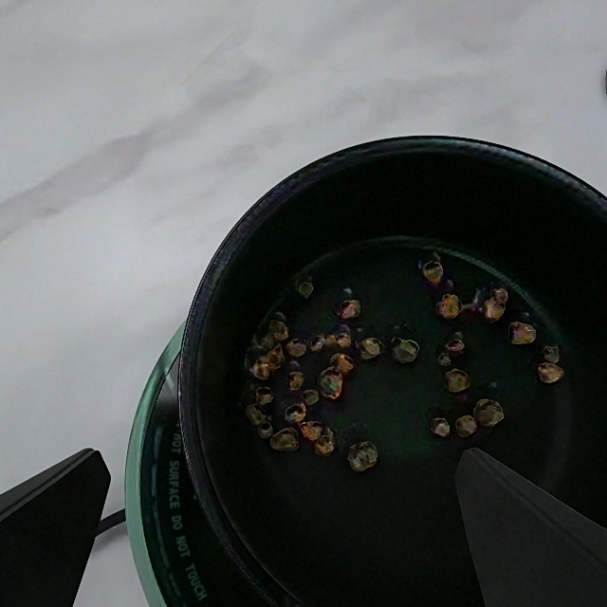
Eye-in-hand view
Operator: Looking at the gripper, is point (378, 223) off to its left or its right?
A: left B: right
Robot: B
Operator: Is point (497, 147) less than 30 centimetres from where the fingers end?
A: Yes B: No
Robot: A
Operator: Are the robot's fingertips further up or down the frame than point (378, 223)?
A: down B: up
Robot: A
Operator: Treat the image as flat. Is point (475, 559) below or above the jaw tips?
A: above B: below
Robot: B
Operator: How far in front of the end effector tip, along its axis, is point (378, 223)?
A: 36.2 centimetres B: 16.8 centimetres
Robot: B
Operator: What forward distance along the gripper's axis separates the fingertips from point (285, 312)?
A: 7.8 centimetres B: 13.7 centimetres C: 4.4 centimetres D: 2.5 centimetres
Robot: B
